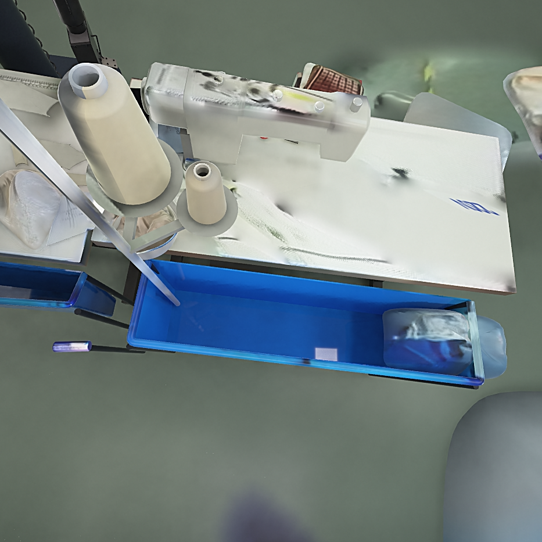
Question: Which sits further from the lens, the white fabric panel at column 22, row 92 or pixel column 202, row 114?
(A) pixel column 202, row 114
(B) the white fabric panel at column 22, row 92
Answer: (B)

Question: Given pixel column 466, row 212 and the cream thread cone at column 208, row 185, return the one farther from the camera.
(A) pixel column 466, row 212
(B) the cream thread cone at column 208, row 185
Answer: (A)

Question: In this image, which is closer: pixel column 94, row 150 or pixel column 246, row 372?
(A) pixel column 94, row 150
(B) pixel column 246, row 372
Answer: (A)

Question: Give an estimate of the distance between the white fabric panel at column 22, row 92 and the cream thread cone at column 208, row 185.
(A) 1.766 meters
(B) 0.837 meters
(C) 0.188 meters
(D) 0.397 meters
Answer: (B)

